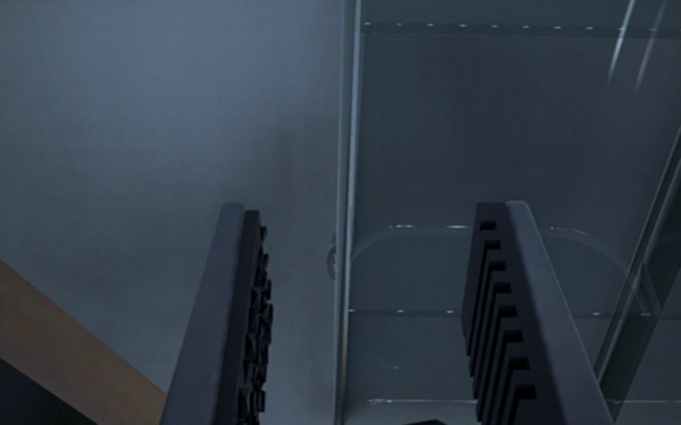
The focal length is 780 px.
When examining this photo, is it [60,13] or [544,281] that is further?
[60,13]

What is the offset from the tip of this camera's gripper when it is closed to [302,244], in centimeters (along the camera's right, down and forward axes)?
(-1.3, -0.1, 5.2)

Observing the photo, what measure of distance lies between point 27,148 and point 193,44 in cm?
4.2

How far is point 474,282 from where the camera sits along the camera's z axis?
0.113m

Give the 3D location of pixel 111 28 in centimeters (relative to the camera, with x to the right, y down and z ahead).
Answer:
(-4.0, -3.3, 13.7)

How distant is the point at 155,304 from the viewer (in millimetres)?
183

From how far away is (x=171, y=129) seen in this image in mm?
151

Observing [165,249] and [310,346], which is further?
[310,346]

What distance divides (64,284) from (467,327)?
0.102 metres

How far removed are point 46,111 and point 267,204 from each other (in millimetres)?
47

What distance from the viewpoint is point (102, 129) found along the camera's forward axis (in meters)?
0.151

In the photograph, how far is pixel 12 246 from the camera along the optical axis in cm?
17.1

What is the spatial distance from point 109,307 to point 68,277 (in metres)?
0.012

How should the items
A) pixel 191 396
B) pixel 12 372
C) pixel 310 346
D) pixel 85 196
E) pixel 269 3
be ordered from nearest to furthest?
pixel 191 396, pixel 269 3, pixel 85 196, pixel 310 346, pixel 12 372

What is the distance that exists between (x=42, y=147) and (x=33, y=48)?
0.072 feet

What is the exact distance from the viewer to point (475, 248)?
112mm

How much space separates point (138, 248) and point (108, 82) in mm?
42

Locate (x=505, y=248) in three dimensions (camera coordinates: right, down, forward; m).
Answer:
(0.022, 0.005, 0.103)

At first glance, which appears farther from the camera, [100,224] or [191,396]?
[100,224]

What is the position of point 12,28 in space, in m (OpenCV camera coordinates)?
(-0.058, -0.032, 0.137)

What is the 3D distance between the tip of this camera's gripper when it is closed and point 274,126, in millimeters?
44

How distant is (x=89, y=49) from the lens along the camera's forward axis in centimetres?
14.0

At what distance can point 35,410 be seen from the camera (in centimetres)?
51.8

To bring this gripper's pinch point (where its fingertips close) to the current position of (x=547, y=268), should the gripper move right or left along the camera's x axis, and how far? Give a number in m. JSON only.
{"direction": "right", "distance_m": 0.022}

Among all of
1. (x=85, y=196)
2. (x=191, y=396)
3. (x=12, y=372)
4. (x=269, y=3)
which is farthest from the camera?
(x=12, y=372)

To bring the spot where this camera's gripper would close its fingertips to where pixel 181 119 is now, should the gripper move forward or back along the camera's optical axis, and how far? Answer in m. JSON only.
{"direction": "forward", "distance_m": 0.031}

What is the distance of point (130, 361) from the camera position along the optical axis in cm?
19.6
